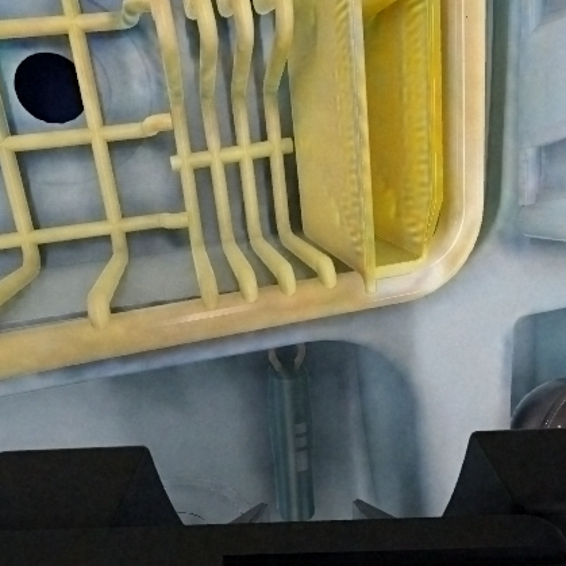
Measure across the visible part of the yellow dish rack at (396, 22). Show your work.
Actual size ~ 12.3 cm
Opposite edges: (3, 175), (483, 175)
Apparent size = 483 - 3 = 480 px
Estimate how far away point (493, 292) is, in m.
0.11
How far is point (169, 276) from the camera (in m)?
0.12
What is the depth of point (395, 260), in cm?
10.2
